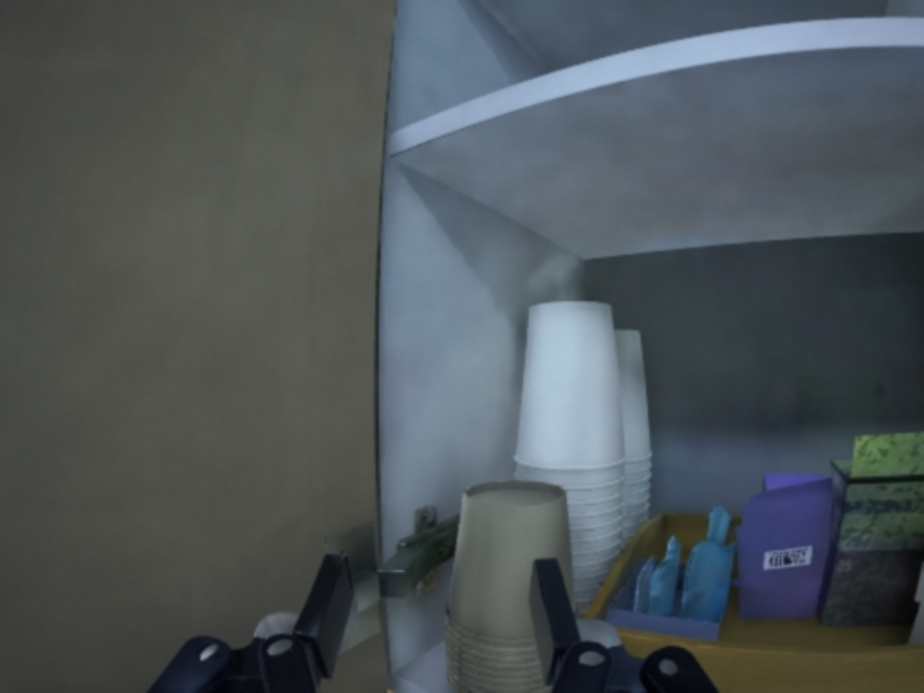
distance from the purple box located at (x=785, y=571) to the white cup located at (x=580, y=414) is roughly 17.7 centimeters
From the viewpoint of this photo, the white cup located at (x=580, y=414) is 27.0 centimeters away.
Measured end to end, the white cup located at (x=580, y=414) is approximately 10.6 centimeters.
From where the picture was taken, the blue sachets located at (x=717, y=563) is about 22.7 centimeters away.
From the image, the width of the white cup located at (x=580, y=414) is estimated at 6.4 centimeters.
